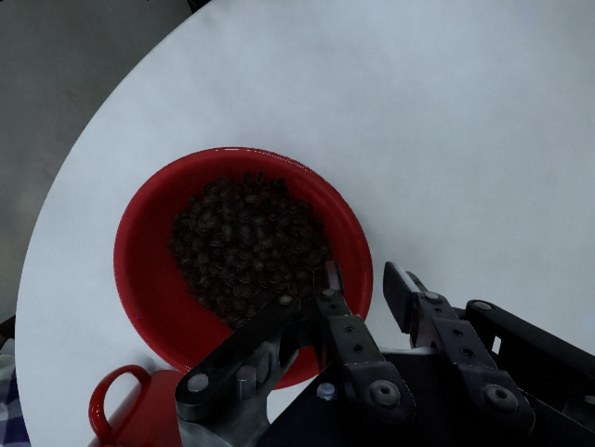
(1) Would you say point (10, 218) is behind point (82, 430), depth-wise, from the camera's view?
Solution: yep
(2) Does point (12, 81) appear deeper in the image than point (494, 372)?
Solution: yep
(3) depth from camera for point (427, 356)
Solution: ~9 centimetres
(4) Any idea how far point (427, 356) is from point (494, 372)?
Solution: ~2 centimetres
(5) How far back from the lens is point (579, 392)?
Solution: ~8 centimetres
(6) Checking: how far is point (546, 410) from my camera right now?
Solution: ~7 centimetres
